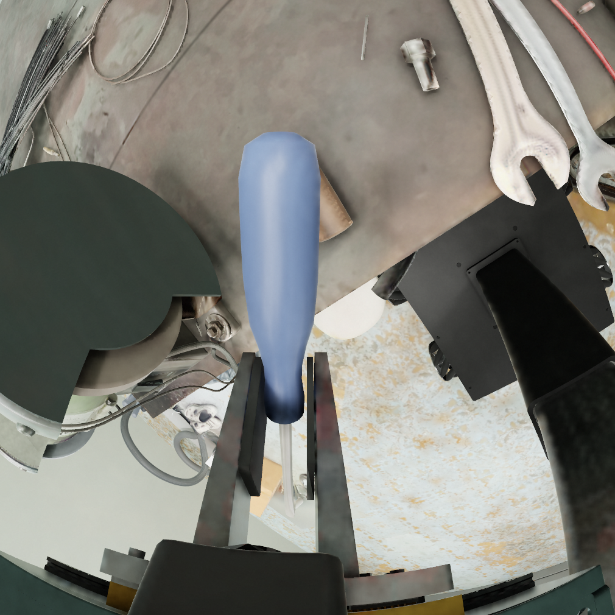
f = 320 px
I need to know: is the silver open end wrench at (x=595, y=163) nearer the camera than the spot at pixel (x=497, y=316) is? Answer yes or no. yes
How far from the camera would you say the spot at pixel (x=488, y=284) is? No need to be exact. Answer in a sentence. The camera sees the spot at pixel (x=488, y=284) at a depth of 66 cm.
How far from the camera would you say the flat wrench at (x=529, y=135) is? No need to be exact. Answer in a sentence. Along the camera's viewing axis, the flat wrench at (x=529, y=135) is 12 cm out.
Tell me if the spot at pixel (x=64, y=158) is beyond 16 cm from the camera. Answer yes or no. yes
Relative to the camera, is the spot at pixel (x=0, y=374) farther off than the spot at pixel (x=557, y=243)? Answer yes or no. no
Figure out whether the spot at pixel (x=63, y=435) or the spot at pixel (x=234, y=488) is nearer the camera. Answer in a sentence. Between the spot at pixel (x=63, y=435) and the spot at pixel (x=234, y=488), the nearer to the camera turns out to be the spot at pixel (x=234, y=488).
